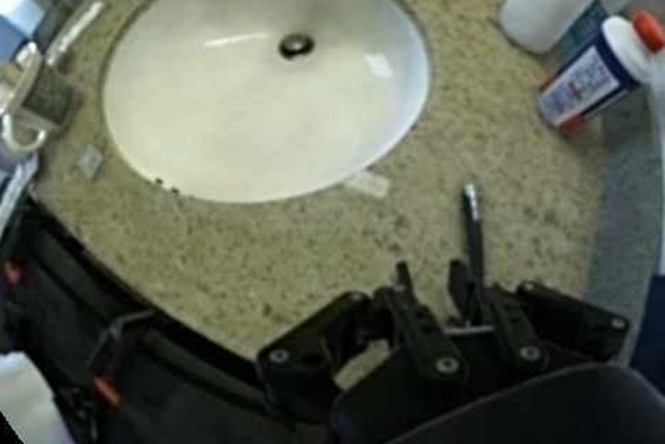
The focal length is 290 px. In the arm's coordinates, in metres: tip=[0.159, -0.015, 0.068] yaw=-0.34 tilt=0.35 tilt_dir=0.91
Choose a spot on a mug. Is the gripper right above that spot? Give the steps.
Mug: pixel (55, 104)
Where the gripper would land: (407, 271)
Offset right in the picture: about -0.399 m
Offset up in the picture: about 0.148 m
Picture right, in the arm's axes = (cos(yaw), sin(yaw)) = (cos(-0.34), sin(-0.34)) = (0.943, -0.333)
Picture up, in the arm's axes = (-sin(yaw), cos(yaw)) = (0.333, 0.943)
Move = offset right * picture right + offset up * picture up = -0.399 * (0.943, -0.333) + 0.148 * (0.333, 0.943) = (-0.327, 0.272) m
New position = tip + move = (0.159, -0.015) + (-0.327, 0.272) = (-0.168, 0.257) m
Length of the move = sqrt((-0.327)^2 + 0.272^2) = 0.425 m
Lined up (within 0.02 m)? 0.425 >= 0.02, so no
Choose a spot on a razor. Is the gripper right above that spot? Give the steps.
Razor: pixel (473, 236)
Where the gripper would land: (407, 271)
Offset right in the picture: about 0.051 m
Offset up in the picture: about 0.027 m
Picture right, in the arm's axes = (cos(yaw), sin(yaw)) = (cos(-0.34), sin(-0.34)) = (0.943, -0.333)
Picture up, in the arm's axes = (-sin(yaw), cos(yaw)) = (0.333, 0.943)
Move = offset right * picture right + offset up * picture up = 0.051 * (0.943, -0.333) + 0.027 * (0.333, 0.943) = (0.057, 0.008) m
New position = tip + move = (0.159, -0.015) + (0.057, 0.008) = (0.216, -0.007) m
Length of the move = sqrt(0.057^2 + 0.008^2) = 0.058 m
Lined up (within 0.02 m)? 0.058 >= 0.02, so no
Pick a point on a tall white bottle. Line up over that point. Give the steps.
Tall white bottle: pixel (534, 10)
Where the gripper would land: (407, 271)
Offset right in the picture: about 0.143 m
Offset up in the picture: about 0.251 m
Picture right, in the arm's axes = (cos(yaw), sin(yaw)) = (cos(-0.34), sin(-0.34)) = (0.943, -0.333)
Picture up, in the arm's axes = (-sin(yaw), cos(yaw)) = (0.333, 0.943)
Move = offset right * picture right + offset up * picture up = 0.143 * (0.943, -0.333) + 0.251 * (0.333, 0.943) = (0.218, 0.189) m
New position = tip + move = (0.159, -0.015) + (0.218, 0.189) = (0.377, 0.174) m
Length of the move = sqrt(0.218^2 + 0.189^2) = 0.289 m
Lined up before the move (within 0.02 m)? 0.289 >= 0.02, so no
